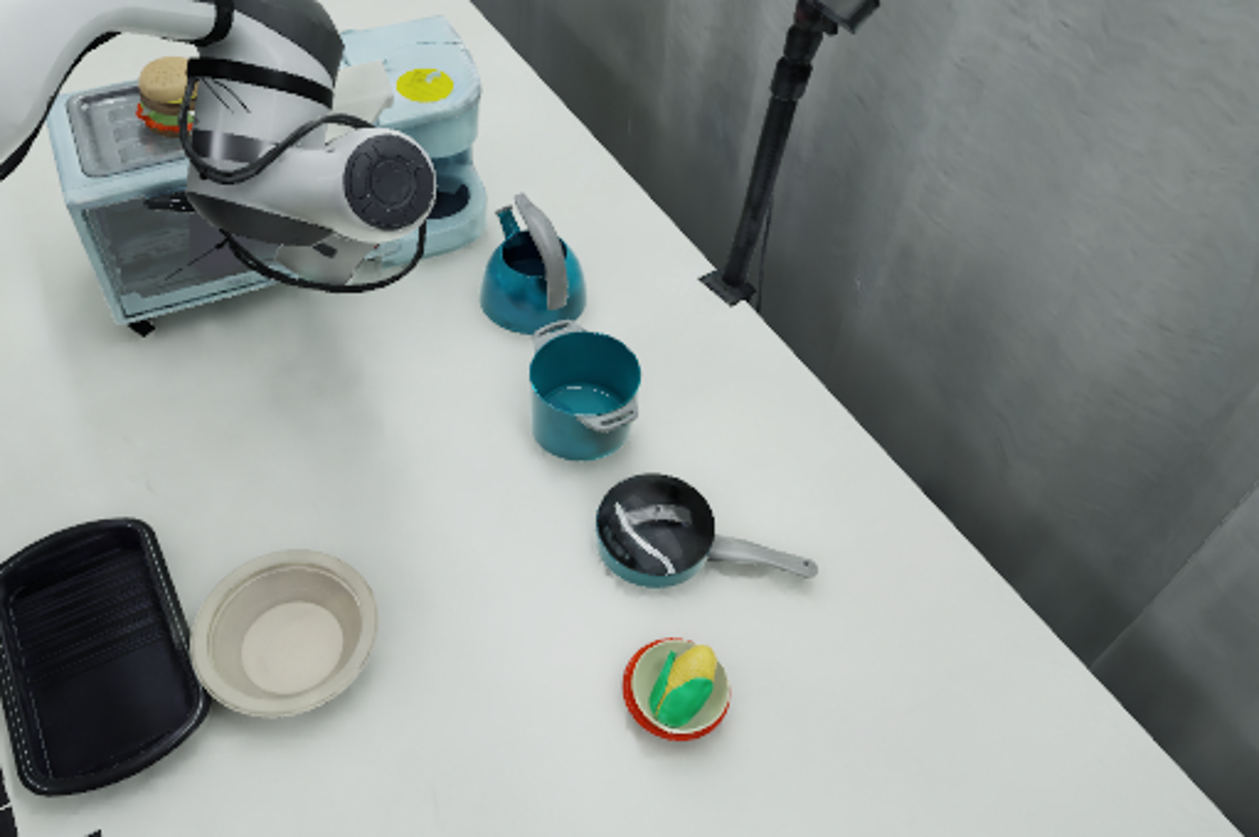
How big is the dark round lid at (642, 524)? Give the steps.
Physical size ≈ 11.1 cm
Opposite edges: (596, 524), (713, 524)
Apparent size = 713 - 596 = 117 px
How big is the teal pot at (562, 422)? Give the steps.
Physical size ≈ 13.4 cm
Opposite edges: (585, 330), (585, 459)
Apparent size = 459 - 330 = 129 px
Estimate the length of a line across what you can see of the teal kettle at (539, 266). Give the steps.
Physical size ≈ 10.7 cm
Opposite edges: (490, 256), (583, 276)
Apparent size = √((583 - 490)² + (276 - 256)²) = 95 px
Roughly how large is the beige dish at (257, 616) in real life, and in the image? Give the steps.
Physical size ≈ 15.8 cm
Opposite edges: (192, 632), (376, 632)
Apparent size = 376 - 192 = 184 px
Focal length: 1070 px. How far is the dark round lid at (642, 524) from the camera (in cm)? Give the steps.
Distance = focal length × physical size / apparent size = 1070 × 11.1 / 117 = 101.5 cm
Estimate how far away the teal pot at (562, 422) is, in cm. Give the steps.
Distance = focal length × physical size / apparent size = 1070 × 13.4 / 129 = 111.1 cm
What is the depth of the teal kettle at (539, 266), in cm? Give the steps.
Distance = focal length × physical size / apparent size = 1070 × 10.7 / 95 = 120.5 cm
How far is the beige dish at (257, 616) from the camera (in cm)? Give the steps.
Distance = focal length × physical size / apparent size = 1070 × 15.8 / 184 = 91.9 cm
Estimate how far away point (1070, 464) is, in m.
1.134
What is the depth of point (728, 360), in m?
1.192
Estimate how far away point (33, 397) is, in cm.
112.6
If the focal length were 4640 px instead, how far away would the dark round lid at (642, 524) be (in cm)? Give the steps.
Distance = focal length × physical size / apparent size = 4640 × 11.1 / 117 = 440.2 cm
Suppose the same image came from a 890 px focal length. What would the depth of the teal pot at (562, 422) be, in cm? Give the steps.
Distance = focal length × physical size / apparent size = 890 × 13.4 / 129 = 92.4 cm
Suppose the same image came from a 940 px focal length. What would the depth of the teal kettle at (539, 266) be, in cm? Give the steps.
Distance = focal length × physical size / apparent size = 940 × 10.7 / 95 = 105.9 cm
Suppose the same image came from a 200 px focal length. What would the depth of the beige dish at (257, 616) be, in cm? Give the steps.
Distance = focal length × physical size / apparent size = 200 × 15.8 / 184 = 17.2 cm
